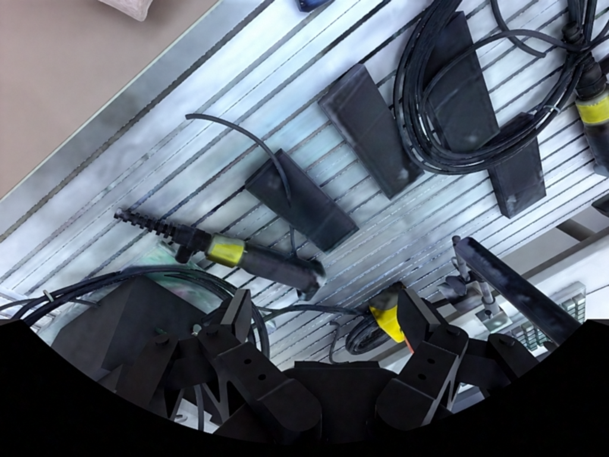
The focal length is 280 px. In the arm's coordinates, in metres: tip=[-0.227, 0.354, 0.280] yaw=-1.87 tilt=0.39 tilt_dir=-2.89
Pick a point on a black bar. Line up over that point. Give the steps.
Black bar: pixel (311, 200)
Spot straight below the gripper: (280, 177)
Offset right in the picture ≈ 0.037 m
Offset up in the picture ≈ -0.034 m
Picture right, in the arm's axes = (cos(yaw), sin(yaw)) = (cos(-1.87), sin(-1.87)) = (-0.295, -0.956)
Picture up, in the arm's axes = (-sin(yaw), cos(yaw)) = (0.956, -0.295)
Move = offset right × picture right + offset up × picture up = 0.037 × (-0.295, -0.956) + (-0.034) × (0.956, -0.295) = (-0.043, -0.025) m
New position = tip + move = (-0.227, 0.354) + (-0.043, -0.025) = (-0.270, 0.329) m
Distance to move = √((-0.043)² + (-0.025)²) = 0.050 m
Lined up before the move (within 0.02 m)? 0.050 ≥ 0.02, so no
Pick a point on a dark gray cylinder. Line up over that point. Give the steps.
Dark gray cylinder: pixel (288, 263)
Spot straight below the gripper: (280, 177)
Offset right in the picture ≈ 0.003 m
Offset up in the picture ≈ -0.118 m
Picture right, in the arm's axes = (cos(yaw), sin(yaw)) = (cos(-1.87), sin(-1.87)) = (-0.295, -0.956)
Picture up, in the arm's axes = (-sin(yaw), cos(yaw)) = (0.956, -0.295)
Move = offset right × picture right + offset up × picture up = 0.003 × (-0.295, -0.956) + (-0.118) × (0.956, -0.295) = (-0.114, 0.032) m
New position = tip + move = (-0.227, 0.354) + (-0.114, 0.032) = (-0.341, 0.386) m
Distance to move = √((-0.114)² + 0.032²) = 0.118 m
Lined up before the move (within 0.02 m)? 0.118 ≥ 0.02, so no
